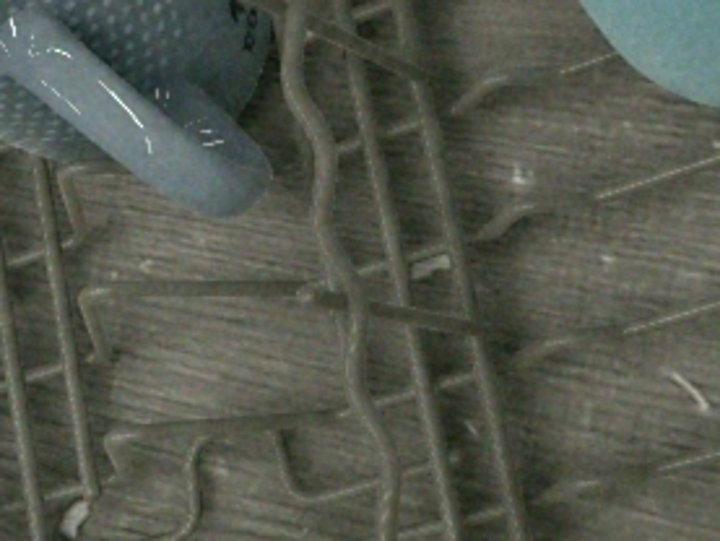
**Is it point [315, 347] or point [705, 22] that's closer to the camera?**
Looks like point [705, 22].

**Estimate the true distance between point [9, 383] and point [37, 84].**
~100 millimeters

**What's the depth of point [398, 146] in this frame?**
It's 372 millimeters away.

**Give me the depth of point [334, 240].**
I'd say 300 millimeters.

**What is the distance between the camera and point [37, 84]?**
Roughly 323 millimeters from the viewpoint.

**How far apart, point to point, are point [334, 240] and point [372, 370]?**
73 millimeters or so.

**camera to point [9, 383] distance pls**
I'd say 398 millimeters.

